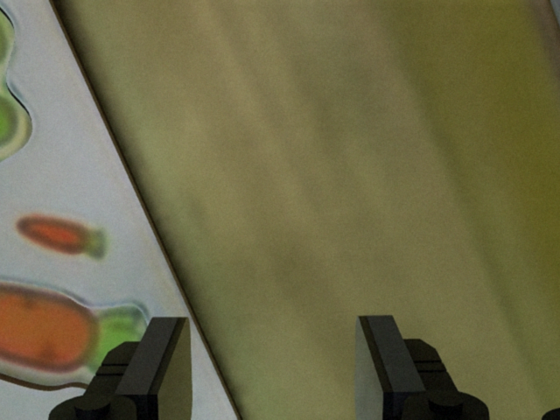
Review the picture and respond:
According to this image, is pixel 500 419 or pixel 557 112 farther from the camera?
pixel 500 419

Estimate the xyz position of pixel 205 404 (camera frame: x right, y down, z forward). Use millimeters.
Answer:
(-22, 57, 236)

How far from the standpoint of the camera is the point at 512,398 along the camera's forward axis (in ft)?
0.80

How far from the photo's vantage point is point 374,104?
22.5cm

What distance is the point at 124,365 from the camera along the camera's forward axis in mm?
142

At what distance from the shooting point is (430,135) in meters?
0.23

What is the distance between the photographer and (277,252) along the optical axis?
23.4 centimetres

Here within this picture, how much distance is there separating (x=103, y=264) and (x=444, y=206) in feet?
0.32

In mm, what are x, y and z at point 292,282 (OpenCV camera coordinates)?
(4, 21, 236)

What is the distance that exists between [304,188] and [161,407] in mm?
115

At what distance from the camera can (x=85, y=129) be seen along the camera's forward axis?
0.22 metres

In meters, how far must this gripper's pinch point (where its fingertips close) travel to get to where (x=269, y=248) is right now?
0.08

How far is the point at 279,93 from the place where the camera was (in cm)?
22.4

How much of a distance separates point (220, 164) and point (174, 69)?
1.15 inches

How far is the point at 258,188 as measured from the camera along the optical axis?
0.23m

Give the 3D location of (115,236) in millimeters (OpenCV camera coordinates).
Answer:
(-46, 7, 225)

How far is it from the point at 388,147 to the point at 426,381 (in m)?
0.10

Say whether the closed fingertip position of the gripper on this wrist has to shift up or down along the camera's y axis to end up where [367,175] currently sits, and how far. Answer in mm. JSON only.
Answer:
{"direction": "up", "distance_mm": 42}

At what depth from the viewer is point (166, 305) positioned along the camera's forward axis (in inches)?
9.02

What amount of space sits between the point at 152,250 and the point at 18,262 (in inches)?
1.48

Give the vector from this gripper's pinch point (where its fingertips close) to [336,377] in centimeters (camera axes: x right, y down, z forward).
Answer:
(1.8, 1.9, 8.9)

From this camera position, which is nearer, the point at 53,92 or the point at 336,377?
the point at 53,92

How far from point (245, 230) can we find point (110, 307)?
44 millimetres

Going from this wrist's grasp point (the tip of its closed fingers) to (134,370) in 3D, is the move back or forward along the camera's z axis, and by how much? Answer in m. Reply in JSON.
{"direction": "back", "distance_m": 0.024}
